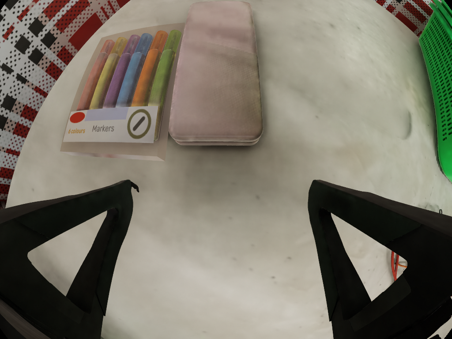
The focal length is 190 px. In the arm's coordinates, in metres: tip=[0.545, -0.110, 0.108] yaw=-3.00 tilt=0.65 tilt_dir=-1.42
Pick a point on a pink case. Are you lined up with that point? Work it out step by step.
Pink case: pixel (227, 44)
Going straight down, the gripper lands at: (220, 194)
Error right in the image ≈ 0.004 m
Error up in the image ≈ 0.124 m
Image right, in the arm's axes = (cos(yaw), sin(yaw)) = (cos(-3.00), sin(-3.00)) = (-0.990, -0.141)
Image up, in the arm's axes = (-sin(yaw), cos(yaw)) = (0.141, -0.990)
Move = error right · image right + error up · image up = 0.004 · (-0.990, -0.141) + 0.124 · (0.141, -0.990) = (0.014, -0.123) m
Target = tip + move = (0.545, -0.110) + (0.014, -0.123) = (0.559, -0.233) m
Distance to move = √(0.014² + (-0.123)²) = 0.124 m
Lined up (within 0.02 m)? 0.124 ≥ 0.02, so no
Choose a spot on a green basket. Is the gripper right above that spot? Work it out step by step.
Green basket: pixel (441, 151)
Going straight down, the gripper lands at: (220, 194)
Error right in the image ≈ 0.287 m
Error up in the image ≈ 0.041 m
Image right, in the arm's axes = (cos(yaw), sin(yaw)) = (cos(-3.00), sin(-3.00)) = (-0.990, -0.141)
Image up, in the arm's axes = (-sin(yaw), cos(yaw)) = (0.141, -0.990)
Move = error right · image right + error up · image up = 0.287 · (-0.990, -0.141) + 0.041 · (0.141, -0.990) = (-0.278, -0.081) m
Target = tip + move = (0.545, -0.110) + (-0.278, -0.081) = (0.267, -0.191) m
Distance to move = √((-0.278)² + (-0.081)²) = 0.290 m
Lined up (within 0.02 m)? 0.290 ≥ 0.02, so no
